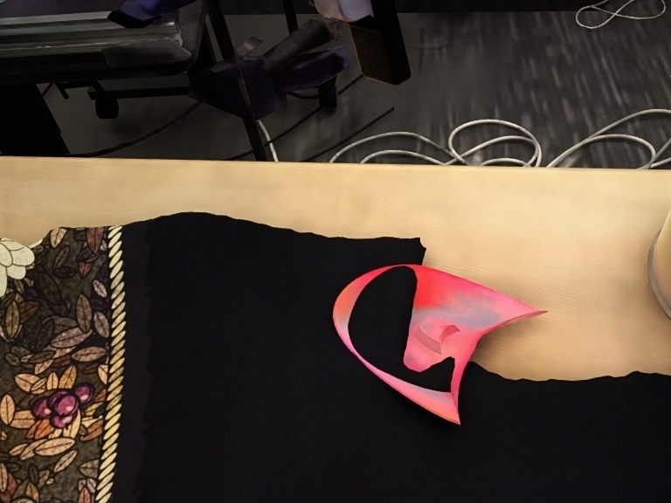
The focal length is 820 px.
Operator: For this image, determine the depth of pixel (22, 444).
Robot: Roughly 37.3cm.
Operator: whats closer to the camera pixel (253, 143) or pixel (476, 469)
Robot: Pixel (476, 469), by the look of it.
Operator: Let me know the depth of pixel (480, 36).
Robot: Roughly 200.8cm.
Operator: Determine whether pixel (35, 115) is positioned farther from the camera than pixel (463, 419).
Robot: Yep
Operator: Judging from the image, how far is pixel (35, 115) from pixel (22, 444)?
Robot: I'd say 67.8cm.
Operator: How far does pixel (184, 104) lie from the point of view of this shot?
Robot: Close to 199.8cm.
Operator: Between pixel (184, 104) and pixel (253, 143), what's the distance?
Robot: Just about 118.8cm.
